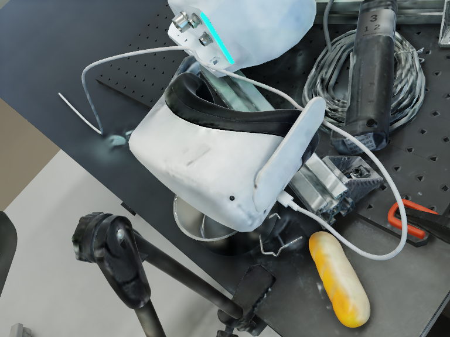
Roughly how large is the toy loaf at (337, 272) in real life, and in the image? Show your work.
Real span ≈ 9.4 cm
Edge pixels: (320, 231), (359, 325)
Span in the image = sqrt((359 - 320)^2 + (325 - 231)^2) = 102 px
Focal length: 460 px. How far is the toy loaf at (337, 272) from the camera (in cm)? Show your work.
Distance from the camera = focal length * real span / span in the image = 460 * 9.4 / 102 = 42.4 cm
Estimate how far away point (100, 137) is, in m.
0.722
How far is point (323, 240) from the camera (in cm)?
44.5
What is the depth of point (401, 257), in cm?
43.2
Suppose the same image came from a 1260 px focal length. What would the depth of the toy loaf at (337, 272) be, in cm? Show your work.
Distance from the camera = focal length * real span / span in the image = 1260 * 9.4 / 102 = 116.1 cm
